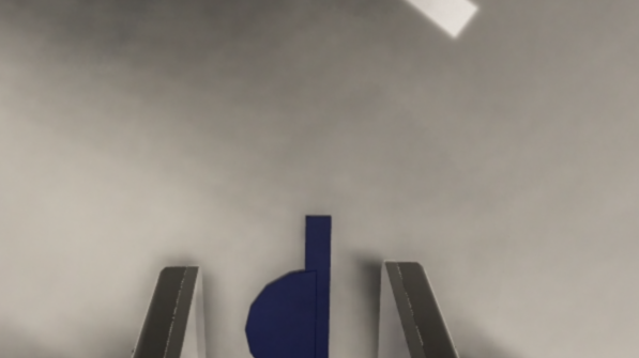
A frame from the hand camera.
the point at (56, 65) left or right of hand: left
the point at (56, 65) up/down offset (gripper frame) (centimetres): up 4
the point at (56, 65) range from camera (centimetres): 13
